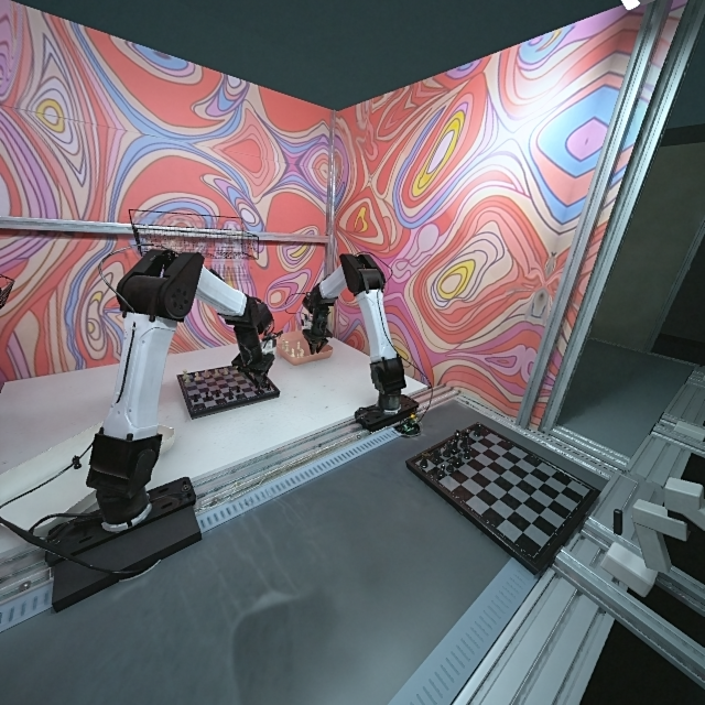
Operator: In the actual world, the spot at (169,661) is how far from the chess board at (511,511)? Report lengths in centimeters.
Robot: 56.8 cm
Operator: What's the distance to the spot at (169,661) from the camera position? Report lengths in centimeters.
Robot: 37.0 cm
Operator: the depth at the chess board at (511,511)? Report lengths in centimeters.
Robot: 58.1 cm
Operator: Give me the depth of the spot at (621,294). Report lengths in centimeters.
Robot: 163.4 cm
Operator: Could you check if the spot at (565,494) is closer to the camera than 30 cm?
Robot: Nope
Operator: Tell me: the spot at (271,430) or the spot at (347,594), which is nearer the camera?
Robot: The spot at (347,594)
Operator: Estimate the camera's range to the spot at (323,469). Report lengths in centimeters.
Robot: 67.2 cm
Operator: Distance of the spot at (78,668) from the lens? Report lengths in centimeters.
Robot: 35.9 cm
